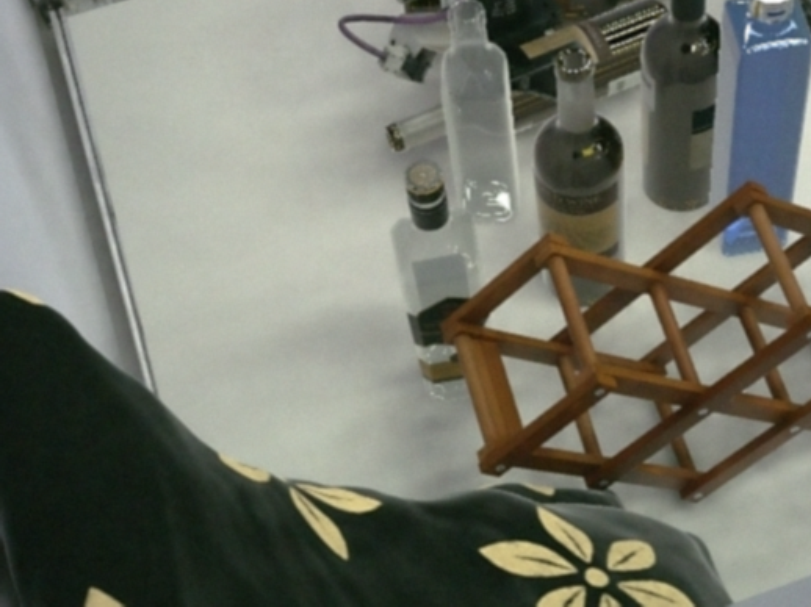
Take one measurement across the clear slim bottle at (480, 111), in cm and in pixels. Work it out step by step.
Physical size ≈ 5.7 cm
Edge pixels: (444, 115), (511, 108)
Apparent size = √((511 − 444)² + (115 − 108)²) = 67 px
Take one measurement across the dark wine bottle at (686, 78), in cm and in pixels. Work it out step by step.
Physical size ≈ 6.6 cm
Edge pixels: (640, 75), (716, 80)
Apparent size = √((716 − 640)² + (80 − 75)²) = 76 px
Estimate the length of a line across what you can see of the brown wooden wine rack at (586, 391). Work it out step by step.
Physical size ≈ 19.9 cm
Edge pixels: (712, 209), (774, 450)
Apparent size = √((774 − 712)² + (450 − 209)²) = 249 px
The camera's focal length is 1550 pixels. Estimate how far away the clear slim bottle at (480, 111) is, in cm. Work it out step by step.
Depth = focal length × physical size ÷ apparent size = 1550 × 5.7 ÷ 67 = 131.9 cm
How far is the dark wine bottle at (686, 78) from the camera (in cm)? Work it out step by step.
Depth = focal length × physical size ÷ apparent size = 1550 × 6.6 ÷ 76 = 134.6 cm
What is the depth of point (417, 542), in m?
0.868
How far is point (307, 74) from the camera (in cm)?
154.9
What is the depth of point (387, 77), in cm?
153.9
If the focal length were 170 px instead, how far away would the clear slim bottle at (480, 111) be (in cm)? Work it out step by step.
Depth = focal length × physical size ÷ apparent size = 170 × 5.7 ÷ 67 = 14.5 cm
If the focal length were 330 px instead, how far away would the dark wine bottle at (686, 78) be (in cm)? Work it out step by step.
Depth = focal length × physical size ÷ apparent size = 330 × 6.6 ÷ 76 = 28.7 cm
